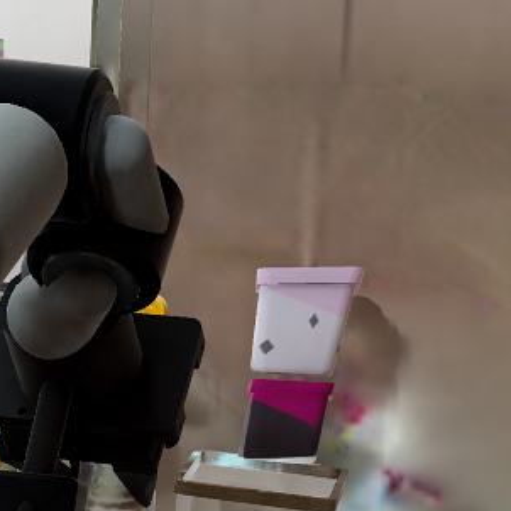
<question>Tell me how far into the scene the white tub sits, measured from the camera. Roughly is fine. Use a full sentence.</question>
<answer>The depth of the white tub is 5 ft.</answer>
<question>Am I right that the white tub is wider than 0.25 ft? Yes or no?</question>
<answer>No</answer>
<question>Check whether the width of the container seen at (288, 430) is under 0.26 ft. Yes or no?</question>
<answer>Yes</answer>
